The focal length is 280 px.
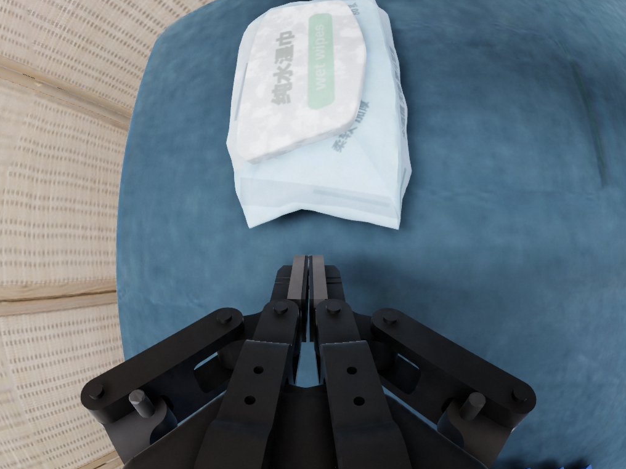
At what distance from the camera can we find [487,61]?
149mm

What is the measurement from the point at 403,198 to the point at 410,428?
141 mm

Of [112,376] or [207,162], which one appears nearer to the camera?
[112,376]

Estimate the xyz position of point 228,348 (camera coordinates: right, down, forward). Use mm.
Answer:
(-27, 37, 81)

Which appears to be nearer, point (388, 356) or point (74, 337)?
point (388, 356)

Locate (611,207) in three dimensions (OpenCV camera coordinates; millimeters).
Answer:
(217, -20, 114)

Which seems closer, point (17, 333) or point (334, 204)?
point (334, 204)

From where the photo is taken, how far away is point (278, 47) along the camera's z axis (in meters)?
0.151

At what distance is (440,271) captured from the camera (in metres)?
0.158

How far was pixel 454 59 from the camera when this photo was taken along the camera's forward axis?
15.8 cm

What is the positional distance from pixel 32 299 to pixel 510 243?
2.397 ft

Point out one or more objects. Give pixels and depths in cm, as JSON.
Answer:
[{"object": "wet wipes pack", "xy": [313, 126], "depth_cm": 13.9}]

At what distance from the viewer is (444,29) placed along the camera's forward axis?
0.160 metres

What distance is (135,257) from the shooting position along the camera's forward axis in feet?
0.811

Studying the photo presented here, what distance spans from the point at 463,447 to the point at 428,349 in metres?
0.031

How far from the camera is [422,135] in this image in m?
0.165

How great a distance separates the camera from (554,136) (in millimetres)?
133

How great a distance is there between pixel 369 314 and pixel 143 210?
23.7 centimetres
